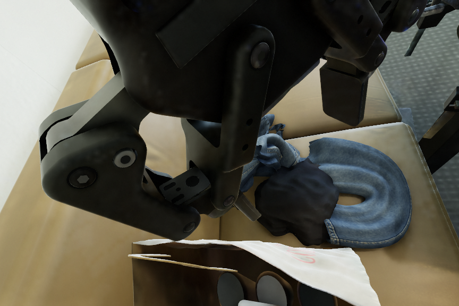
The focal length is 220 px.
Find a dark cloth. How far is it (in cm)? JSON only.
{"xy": [302, 186], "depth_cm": 51.5}
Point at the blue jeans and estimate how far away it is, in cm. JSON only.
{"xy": [345, 168], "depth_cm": 52.2}
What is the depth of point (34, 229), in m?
0.305
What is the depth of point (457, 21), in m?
1.130
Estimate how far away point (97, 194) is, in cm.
5.5
